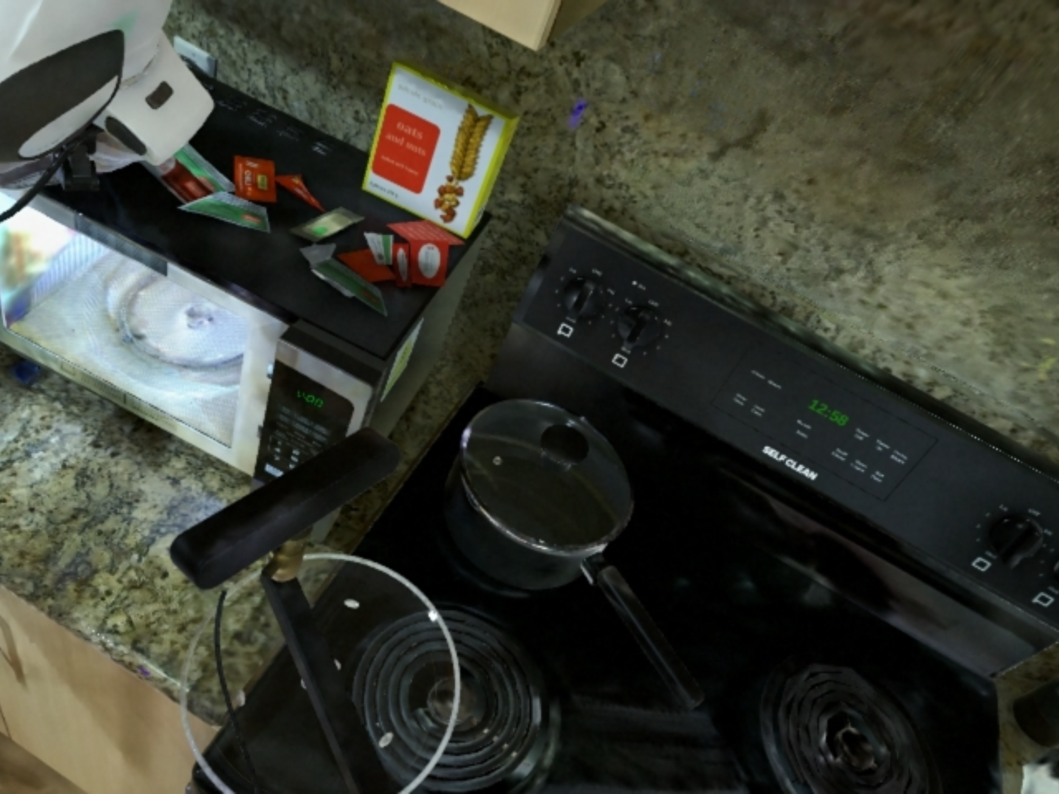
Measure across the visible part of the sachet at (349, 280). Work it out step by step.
True size ~ 7.5 cm
Edges: (319, 261), (383, 302)
Size in pixels = sqrt((383 - 319)**2 + (302 - 261)**2) = 76 px
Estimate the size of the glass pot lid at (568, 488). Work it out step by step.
True size ~ 20.2 cm
Edges: (466, 427), (626, 523)
Size in pixels = sqrt((626 - 466)**2 + (523 - 427)**2) = 187 px
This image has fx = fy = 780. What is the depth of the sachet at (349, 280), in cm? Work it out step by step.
Depth = focal length * true size / size in pixels = 780 * 7.5 / 76 = 77.0 cm
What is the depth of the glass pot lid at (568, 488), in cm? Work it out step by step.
Depth = focal length * true size / size in pixels = 780 * 20.2 / 187 = 84.3 cm
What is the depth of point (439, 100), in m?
0.792
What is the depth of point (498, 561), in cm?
83.3
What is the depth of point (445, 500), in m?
0.885
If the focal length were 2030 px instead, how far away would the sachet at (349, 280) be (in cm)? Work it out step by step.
Depth = focal length * true size / size in pixels = 2030 * 7.5 / 76 = 200.3 cm
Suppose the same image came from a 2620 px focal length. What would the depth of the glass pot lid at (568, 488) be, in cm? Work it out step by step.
Depth = focal length * true size / size in pixels = 2620 * 20.2 / 187 = 283.0 cm
